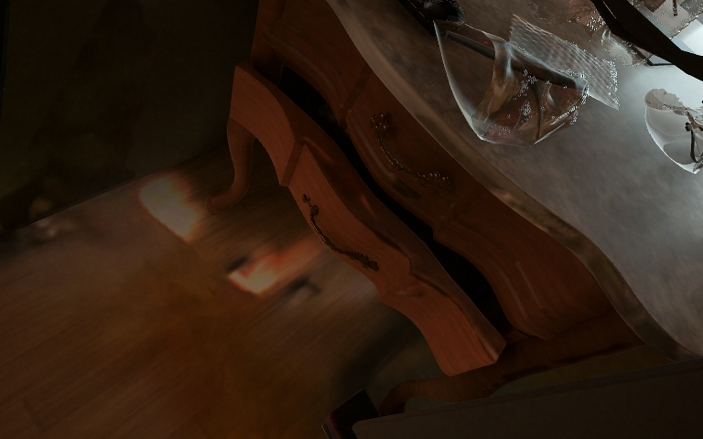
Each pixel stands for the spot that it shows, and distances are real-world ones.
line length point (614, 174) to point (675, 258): 86 mm
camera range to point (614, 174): 375 mm
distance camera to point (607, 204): 349 mm
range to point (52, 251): 692 mm
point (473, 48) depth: 292 mm
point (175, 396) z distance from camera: 650 mm
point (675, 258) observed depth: 344 mm
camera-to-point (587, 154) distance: 376 mm
